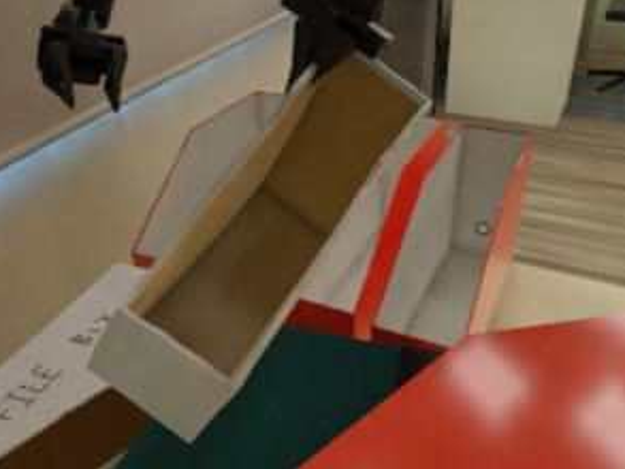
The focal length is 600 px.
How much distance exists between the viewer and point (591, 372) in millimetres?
521

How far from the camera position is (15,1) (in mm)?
1200

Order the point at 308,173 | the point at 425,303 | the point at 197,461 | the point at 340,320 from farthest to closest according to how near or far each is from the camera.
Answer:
the point at 425,303
the point at 340,320
the point at 308,173
the point at 197,461

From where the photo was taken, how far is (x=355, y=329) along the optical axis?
0.792 meters

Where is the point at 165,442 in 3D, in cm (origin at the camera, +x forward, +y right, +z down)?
(61.9, -15.0, 21.3)

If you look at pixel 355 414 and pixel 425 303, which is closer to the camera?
pixel 355 414

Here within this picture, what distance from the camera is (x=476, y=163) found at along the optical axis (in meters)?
1.005

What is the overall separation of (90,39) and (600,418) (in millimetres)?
716

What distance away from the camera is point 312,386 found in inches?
26.35

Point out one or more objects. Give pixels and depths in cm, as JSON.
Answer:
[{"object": "white file box", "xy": [276, 233], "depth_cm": 71.9}]

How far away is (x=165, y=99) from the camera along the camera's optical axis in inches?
67.84

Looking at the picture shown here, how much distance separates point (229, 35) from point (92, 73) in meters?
1.128

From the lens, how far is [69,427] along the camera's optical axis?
0.783 m

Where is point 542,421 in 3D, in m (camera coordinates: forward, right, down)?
(0.478, 0.186, 0.151)

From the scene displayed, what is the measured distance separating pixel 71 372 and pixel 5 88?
0.744m

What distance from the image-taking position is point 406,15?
972 mm

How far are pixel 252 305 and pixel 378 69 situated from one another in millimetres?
280
